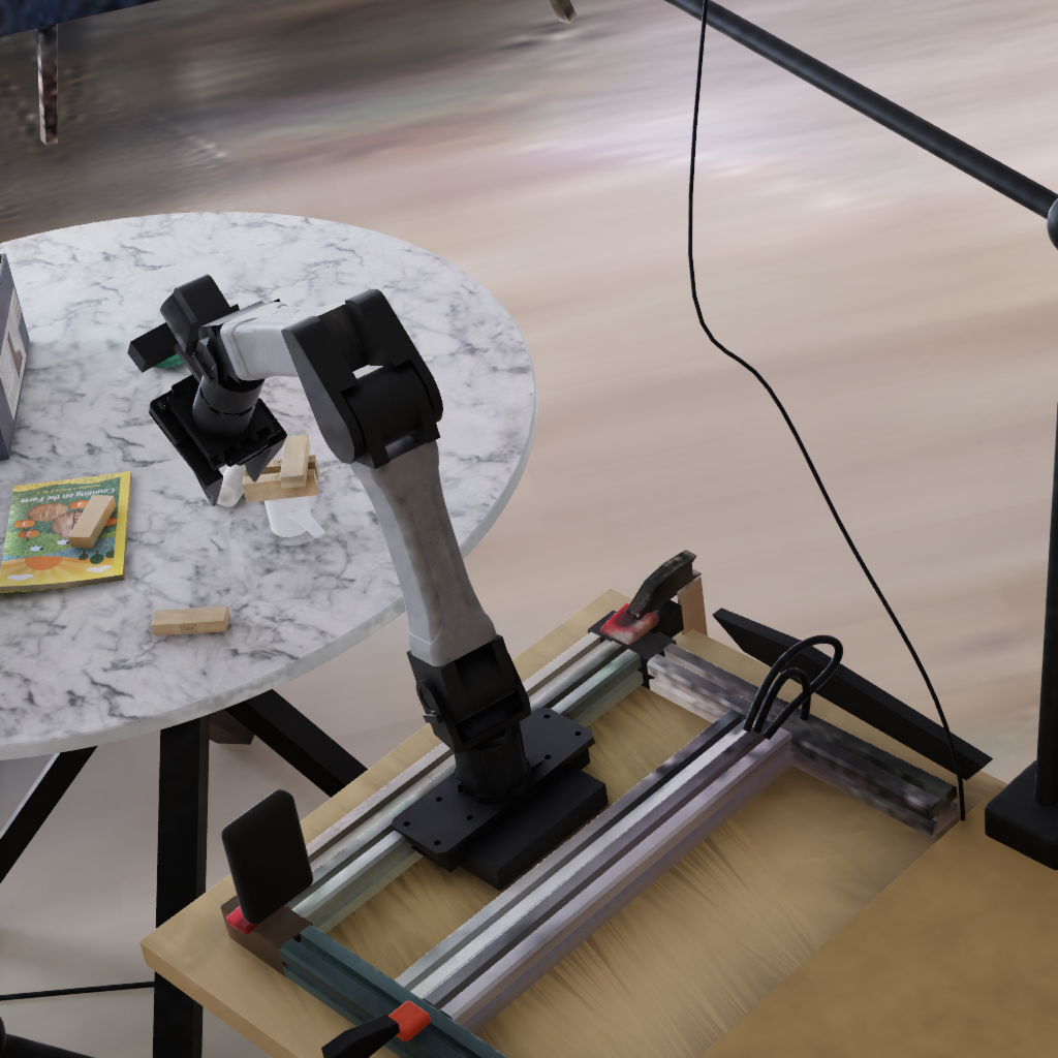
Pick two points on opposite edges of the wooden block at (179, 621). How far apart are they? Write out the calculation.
Actual span ≈ 7.8 cm
Endpoints: (152, 623), (230, 618)
Span in the image = √((230 − 152)² + (623 − 618)²) = 78 px
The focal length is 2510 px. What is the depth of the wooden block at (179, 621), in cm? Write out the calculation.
Depth = focal length × actual span / span in the image = 2510 × 7.8 / 78 = 251.0 cm
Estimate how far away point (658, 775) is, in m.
2.25
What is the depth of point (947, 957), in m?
2.08
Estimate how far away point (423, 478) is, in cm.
211.9
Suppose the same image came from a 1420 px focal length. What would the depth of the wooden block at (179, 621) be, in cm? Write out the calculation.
Depth = focal length × actual span / span in the image = 1420 × 7.8 / 78 = 142.0 cm
